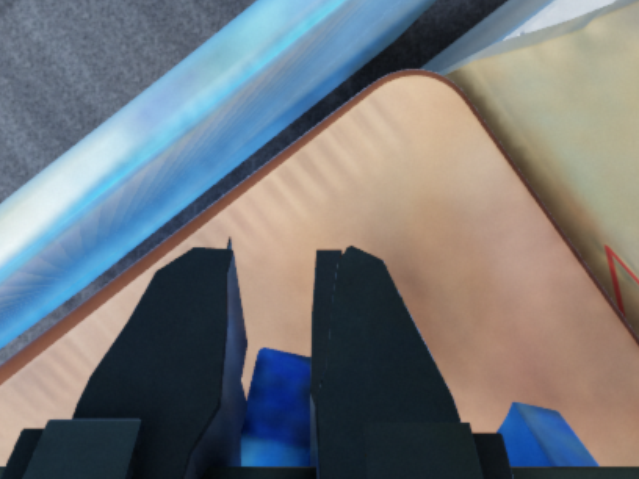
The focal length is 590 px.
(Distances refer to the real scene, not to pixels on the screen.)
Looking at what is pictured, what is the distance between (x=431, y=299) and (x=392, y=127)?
0.042 metres

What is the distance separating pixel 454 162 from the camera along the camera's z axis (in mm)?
133

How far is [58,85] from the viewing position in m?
0.802

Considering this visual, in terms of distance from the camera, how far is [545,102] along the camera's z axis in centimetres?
11.3

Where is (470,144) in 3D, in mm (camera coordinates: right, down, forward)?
(34, -22, 132)

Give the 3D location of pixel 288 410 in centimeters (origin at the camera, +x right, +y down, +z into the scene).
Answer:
(-0.5, 2.6, 9.1)

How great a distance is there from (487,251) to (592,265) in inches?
1.27

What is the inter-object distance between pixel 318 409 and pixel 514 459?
0.182 ft

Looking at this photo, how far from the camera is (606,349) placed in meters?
0.142

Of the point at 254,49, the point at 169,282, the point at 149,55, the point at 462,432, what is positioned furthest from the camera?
the point at 149,55

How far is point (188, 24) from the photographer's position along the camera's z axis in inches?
30.92

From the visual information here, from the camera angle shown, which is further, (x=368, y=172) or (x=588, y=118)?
(x=368, y=172)

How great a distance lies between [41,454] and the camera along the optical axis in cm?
6.1

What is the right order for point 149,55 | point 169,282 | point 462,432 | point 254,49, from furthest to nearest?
point 149,55 → point 254,49 → point 169,282 → point 462,432

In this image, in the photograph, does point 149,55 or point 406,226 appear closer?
point 406,226

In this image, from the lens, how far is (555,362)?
14.3 cm

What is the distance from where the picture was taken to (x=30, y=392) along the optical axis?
0.473 ft

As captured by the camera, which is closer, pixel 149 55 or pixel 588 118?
pixel 588 118

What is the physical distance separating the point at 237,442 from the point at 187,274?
0.081ft

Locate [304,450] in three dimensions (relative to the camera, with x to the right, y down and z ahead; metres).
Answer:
(-0.002, 0.030, 0.084)

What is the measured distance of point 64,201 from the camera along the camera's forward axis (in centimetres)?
12.0

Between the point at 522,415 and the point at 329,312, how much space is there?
50 millimetres

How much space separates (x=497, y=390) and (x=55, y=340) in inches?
4.24
